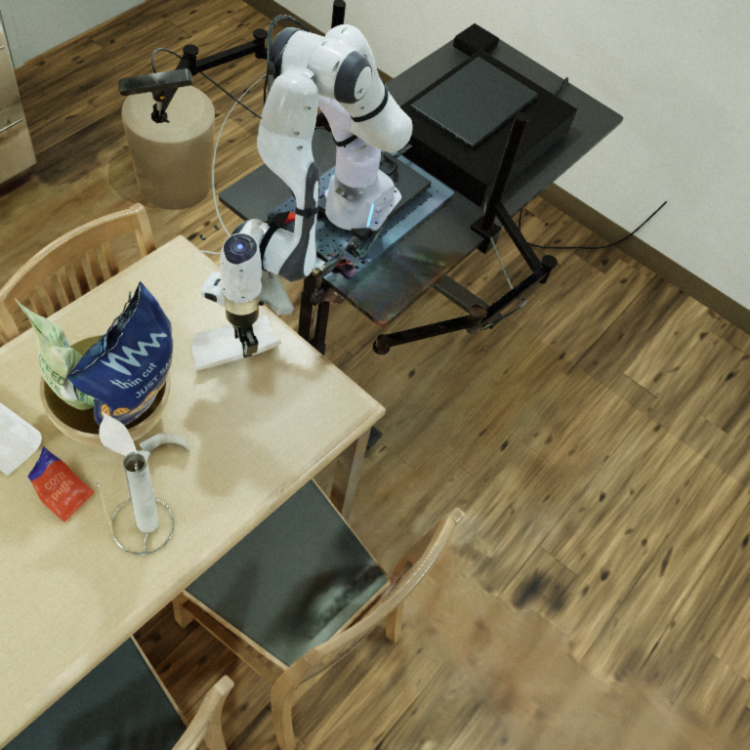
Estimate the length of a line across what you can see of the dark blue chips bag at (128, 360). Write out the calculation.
Physical size ≈ 16.0 cm
Endpoints: (99, 338), (162, 385)
Size in pixels = √((162 - 99)² + (385 - 338)²) = 79 px
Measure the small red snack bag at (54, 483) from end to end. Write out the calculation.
Physical size ≈ 13.0 cm
Endpoints: (35, 465), (79, 507)
Size in pixels = √((79 - 35)² + (507 - 465)²) = 61 px
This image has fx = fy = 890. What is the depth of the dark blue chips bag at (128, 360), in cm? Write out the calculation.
Depth = focal length · physical size / size in pixels = 890 · 16.0 / 79 = 180.3 cm
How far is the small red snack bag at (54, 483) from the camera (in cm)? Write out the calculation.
Depth = focal length · physical size / size in pixels = 890 · 13.0 / 61 = 189.7 cm
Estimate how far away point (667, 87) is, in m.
3.084
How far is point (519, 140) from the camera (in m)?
2.230
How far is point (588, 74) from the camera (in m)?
3.260
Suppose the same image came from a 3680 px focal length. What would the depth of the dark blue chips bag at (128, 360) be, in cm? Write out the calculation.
Depth = focal length · physical size / size in pixels = 3680 · 16.0 / 79 = 745.3 cm
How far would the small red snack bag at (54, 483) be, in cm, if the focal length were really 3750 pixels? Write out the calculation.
Depth = focal length · physical size / size in pixels = 3750 · 13.0 / 61 = 799.2 cm
